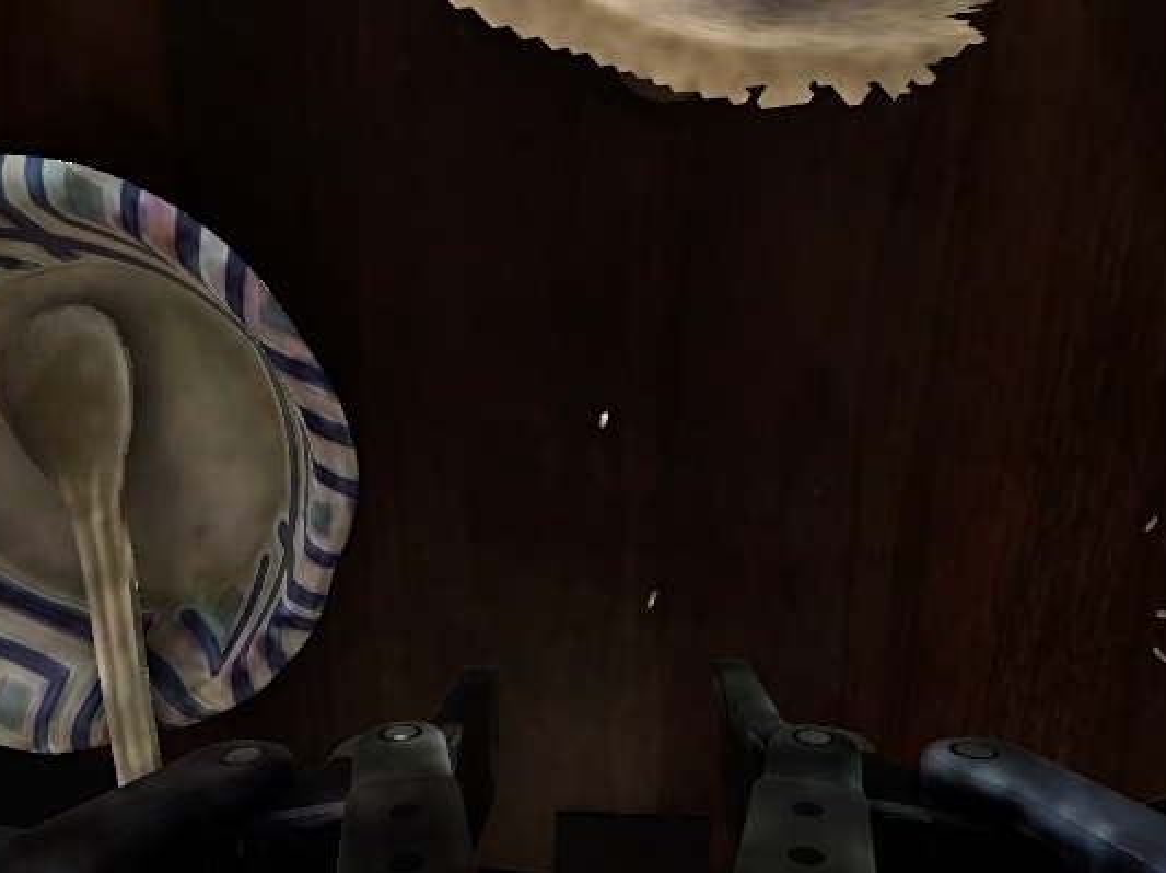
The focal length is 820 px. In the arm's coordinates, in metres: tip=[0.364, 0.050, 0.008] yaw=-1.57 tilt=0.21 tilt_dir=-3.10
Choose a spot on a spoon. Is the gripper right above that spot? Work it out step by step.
Spoon: at (84, 364)
Spot straight below the gripper: (601, 541)
Error right in the image ≈ -0.138 m
Error up in the image ≈ 0.054 m
Image right, in the arm's axes = (cos(yaw), sin(yaw)) = (cos(-1.57), sin(-1.57)) = (0.001, -1.000)
Image up, in the arm's axes = (-sin(yaw), cos(yaw)) = (1.000, 0.001)
Move = error right · image right + error up · image up = -0.138 · (0.001, -1.000) + 0.054 · (1.000, 0.001) = (0.054, 0.138) m
New position = tip + move = (0.364, 0.050) + (0.054, 0.138) = (0.418, 0.188) m
Distance to move = √(0.054² + 0.138²) = 0.148 m
Lined up (within 0.02 m)? 0.148 ≥ 0.02, so no
